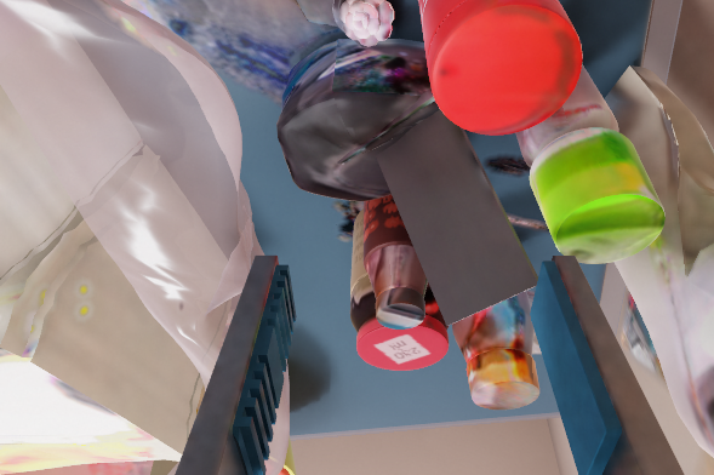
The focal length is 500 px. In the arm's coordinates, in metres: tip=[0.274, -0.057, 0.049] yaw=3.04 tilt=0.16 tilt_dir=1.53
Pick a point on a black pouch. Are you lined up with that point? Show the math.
Black pouch: pixel (404, 149)
Where the gripper would land: (401, 72)
Gap right in the picture ≈ 0.001 m
Gap up in the picture ≈ -0.025 m
Picture right, in the arm's axes = (cos(yaw), sin(yaw)) = (cos(3.04), sin(3.04)) = (-0.995, 0.101)
Picture up, in the arm's axes = (-sin(yaw), cos(yaw)) = (-0.101, -0.995)
Move = gap right · picture right + gap up · picture up = 0.001 · (-0.995, 0.101) + (-0.025) · (-0.101, -0.995) = (0.002, 0.025) m
New position = tip + move = (0.274, -0.057) + (0.002, 0.025) = (0.276, -0.032) m
Length of the move = √(0.002² + 0.025²) = 0.025 m
Lined up (within 0.02 m)? 0.025 ≥ 0.02, so no
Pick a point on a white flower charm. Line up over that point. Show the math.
White flower charm: pixel (358, 23)
Where the gripper would land: (401, 72)
Gap right in the picture ≈ -0.019 m
Gap up in the picture ≈ 0.019 m
Picture right, in the arm's axes = (cos(yaw), sin(yaw)) = (cos(3.04), sin(3.04)) = (-0.995, 0.101)
Picture up, in the arm's axes = (-sin(yaw), cos(yaw)) = (-0.101, -0.995)
Move = gap right · picture right + gap up · picture up = -0.019 · (-0.995, 0.101) + 0.019 · (-0.101, -0.995) = (0.017, -0.021) m
New position = tip + move = (0.274, -0.057) + (0.017, -0.021) = (0.291, -0.078) m
Length of the move = √(0.017² + (-0.021)²) = 0.027 m
Lined up to begin with (within 0.02 m)? 0.027 ≥ 0.02, so no
